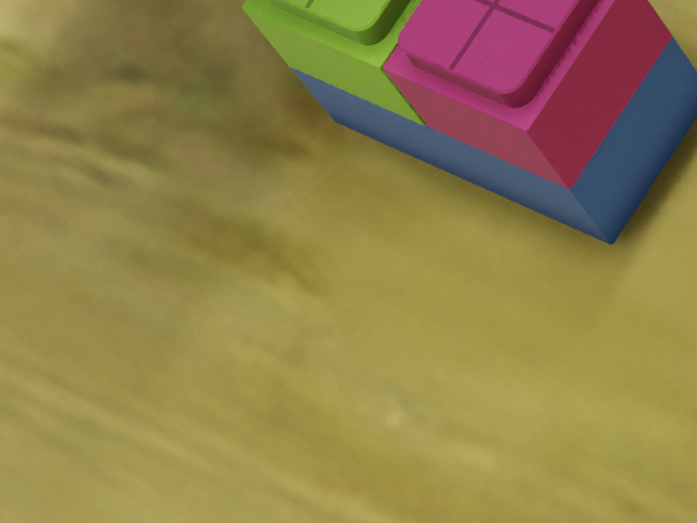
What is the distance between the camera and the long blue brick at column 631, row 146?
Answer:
Approx. 85.3 cm
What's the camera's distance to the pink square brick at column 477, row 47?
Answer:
Approx. 83.5 cm
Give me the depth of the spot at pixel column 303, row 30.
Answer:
Approx. 85.8 cm
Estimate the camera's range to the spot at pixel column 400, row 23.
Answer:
Approx. 85.1 cm
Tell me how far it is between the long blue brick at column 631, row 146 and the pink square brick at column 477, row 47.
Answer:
Approx. 3.5 cm
